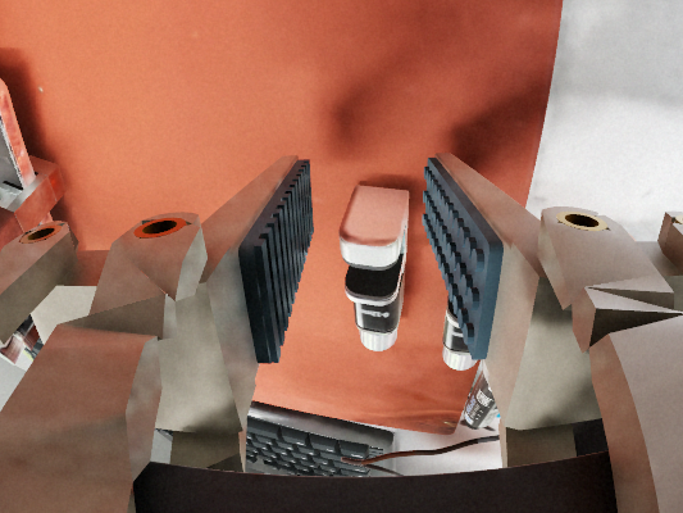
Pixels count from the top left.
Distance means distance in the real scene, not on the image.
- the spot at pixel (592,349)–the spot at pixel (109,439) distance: 3.0 cm
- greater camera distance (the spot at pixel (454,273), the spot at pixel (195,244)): the spot at pixel (454,273)
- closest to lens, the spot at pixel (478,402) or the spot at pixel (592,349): the spot at pixel (592,349)
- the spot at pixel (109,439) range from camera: 1.8 cm
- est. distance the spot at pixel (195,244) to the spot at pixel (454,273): 4.7 cm
